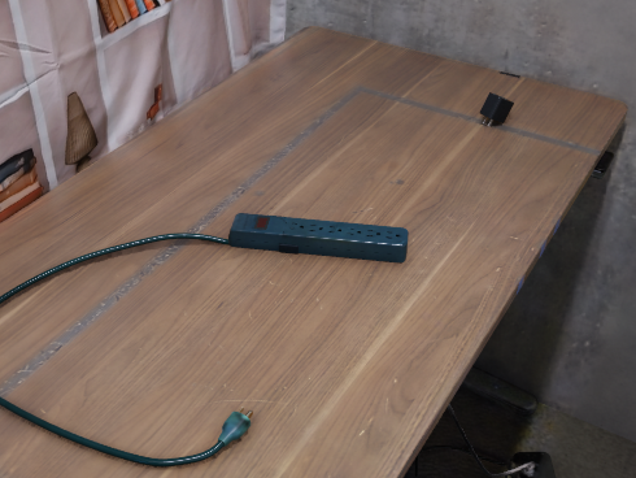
Estimate how far from the lens the surface at (227, 230) is. Round it.
=> ~125 cm
The black power adapter @ (491, 107) is less than 100 cm from camera, true? Write 1 for yes and 0 for no.
=> 0
Which has more distance from the camera: the blue-teal power strip @ (357, 240) or the surface at (578, 294)?
=> the surface at (578, 294)
I'd like to know which is nearer the camera: the surface at (64, 389) or the surface at (613, 60).
=> the surface at (64, 389)
